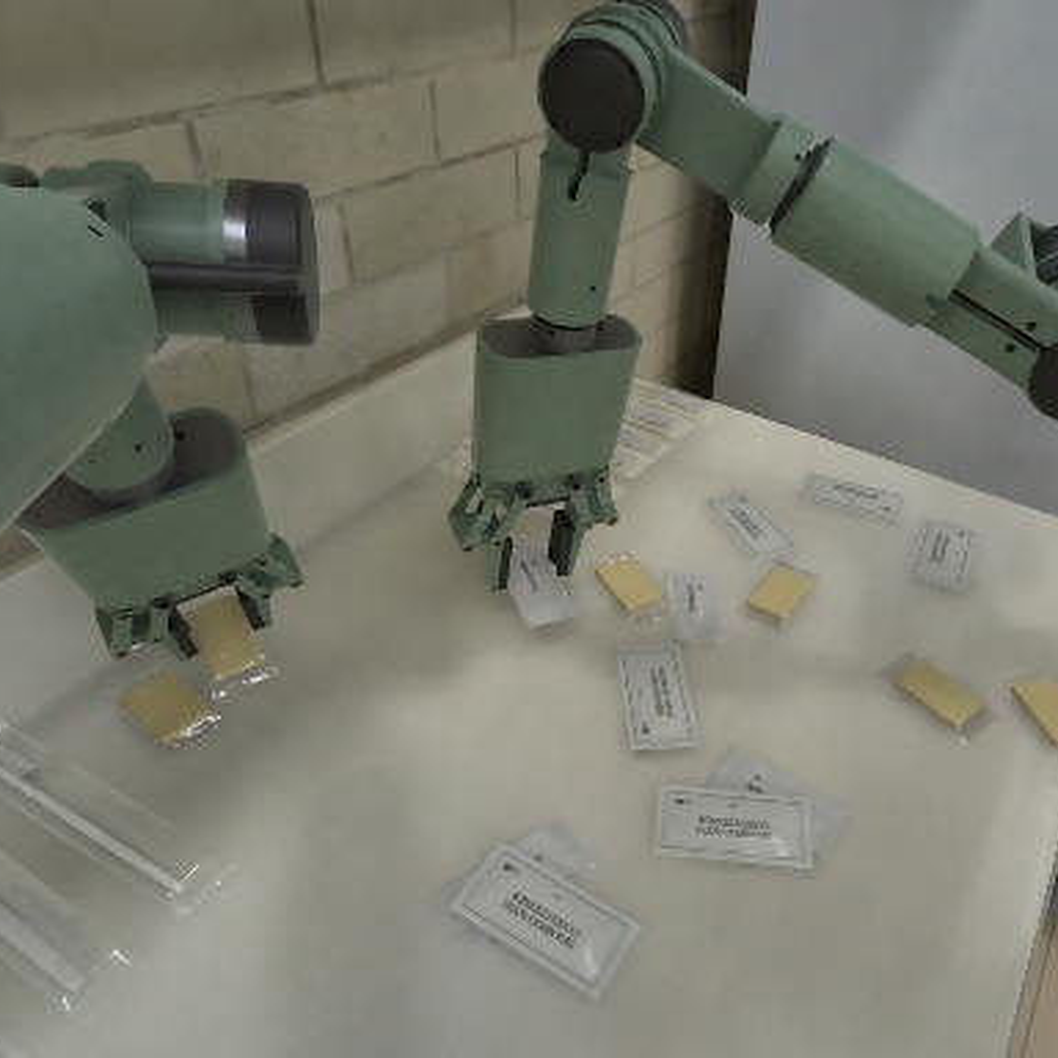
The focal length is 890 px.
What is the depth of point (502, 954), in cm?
46.6
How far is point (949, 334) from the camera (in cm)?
50.3
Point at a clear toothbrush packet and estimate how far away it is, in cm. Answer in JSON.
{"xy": [185, 877], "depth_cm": 47.6}
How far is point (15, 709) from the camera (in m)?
0.561
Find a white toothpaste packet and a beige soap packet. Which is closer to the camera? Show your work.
White toothpaste packet: at (535, 602), depth ≈ 63.6 cm
Beige soap packet: at (180, 706), depth ≈ 57.1 cm
Comparison: 57.1 < 63.6
Closer: beige soap packet
